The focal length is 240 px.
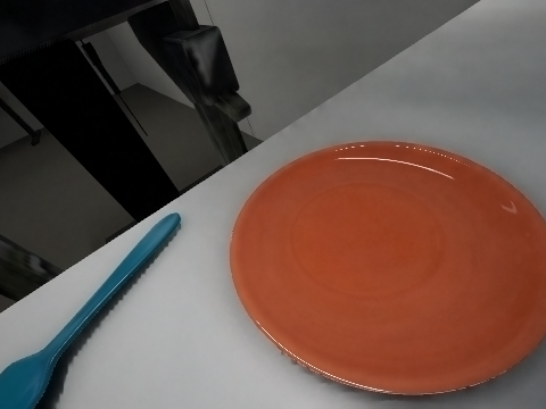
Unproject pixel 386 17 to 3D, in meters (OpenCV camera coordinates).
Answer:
(0.259, -0.433, 0.573)

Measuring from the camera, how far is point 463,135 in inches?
4.75

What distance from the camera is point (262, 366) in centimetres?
7.3

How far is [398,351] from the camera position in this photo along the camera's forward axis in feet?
0.207

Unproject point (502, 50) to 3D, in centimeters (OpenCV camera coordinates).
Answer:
(15.4, -10.4, 17.0)

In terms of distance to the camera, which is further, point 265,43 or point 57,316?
point 265,43

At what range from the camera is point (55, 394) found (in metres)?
0.081

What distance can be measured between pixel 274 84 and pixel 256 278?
1117 mm

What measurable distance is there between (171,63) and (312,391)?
7.99 inches

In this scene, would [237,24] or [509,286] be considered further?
[237,24]

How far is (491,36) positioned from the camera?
0.617 feet

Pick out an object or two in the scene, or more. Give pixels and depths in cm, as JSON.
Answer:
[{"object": "blue toy fork", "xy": [25, 381], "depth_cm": 8.0}, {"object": "orange plate", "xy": [422, 247], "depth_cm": 8.2}]

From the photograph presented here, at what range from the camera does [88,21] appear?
5.14 inches

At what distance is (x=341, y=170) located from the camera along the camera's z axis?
4.66 inches

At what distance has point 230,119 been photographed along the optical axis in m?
0.187

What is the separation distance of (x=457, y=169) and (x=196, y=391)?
0.390 ft

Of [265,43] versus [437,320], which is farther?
[265,43]

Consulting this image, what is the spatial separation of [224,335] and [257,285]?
2.0 cm
